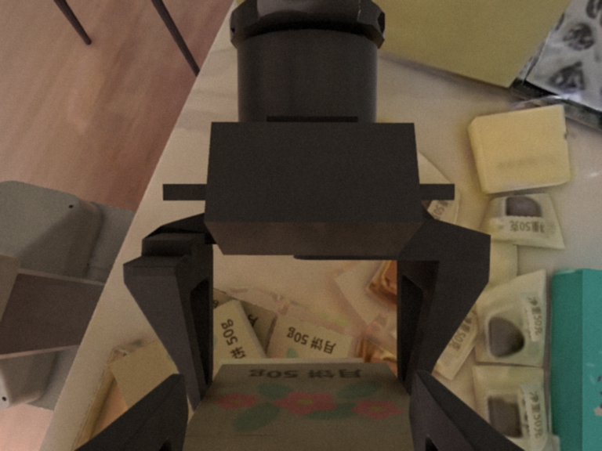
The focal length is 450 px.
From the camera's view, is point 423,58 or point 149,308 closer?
point 149,308

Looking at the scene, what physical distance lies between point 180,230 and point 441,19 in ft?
1.665

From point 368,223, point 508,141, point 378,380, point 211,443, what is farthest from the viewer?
point 508,141

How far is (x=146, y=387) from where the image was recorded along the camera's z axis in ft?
1.442

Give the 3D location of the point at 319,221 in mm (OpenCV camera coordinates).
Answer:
(4, -1, 86)

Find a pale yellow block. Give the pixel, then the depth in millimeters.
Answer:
[518,163], 622 millimeters

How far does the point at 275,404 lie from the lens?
7.03 inches

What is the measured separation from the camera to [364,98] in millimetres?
167

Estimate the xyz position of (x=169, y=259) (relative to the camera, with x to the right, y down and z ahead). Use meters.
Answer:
(-0.050, 0.013, 0.171)

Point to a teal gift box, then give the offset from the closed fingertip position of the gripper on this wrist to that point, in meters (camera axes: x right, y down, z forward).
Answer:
[563,430], offset (0.319, 0.206, 0.431)

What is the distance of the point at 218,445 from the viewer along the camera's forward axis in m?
0.141

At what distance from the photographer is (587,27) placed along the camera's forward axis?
68.6cm

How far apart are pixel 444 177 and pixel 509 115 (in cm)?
12.4

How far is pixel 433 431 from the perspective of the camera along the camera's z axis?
0.304 feet

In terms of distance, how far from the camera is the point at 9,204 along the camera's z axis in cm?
99.5

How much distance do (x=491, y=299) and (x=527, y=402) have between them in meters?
0.128

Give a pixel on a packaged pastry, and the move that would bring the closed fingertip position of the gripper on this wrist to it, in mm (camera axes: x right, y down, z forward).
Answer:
(522, 223), offset (295, -45, 486)

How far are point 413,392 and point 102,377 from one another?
1.687 ft

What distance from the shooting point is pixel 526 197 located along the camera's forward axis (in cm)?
60.6

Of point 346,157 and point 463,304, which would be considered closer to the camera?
point 346,157
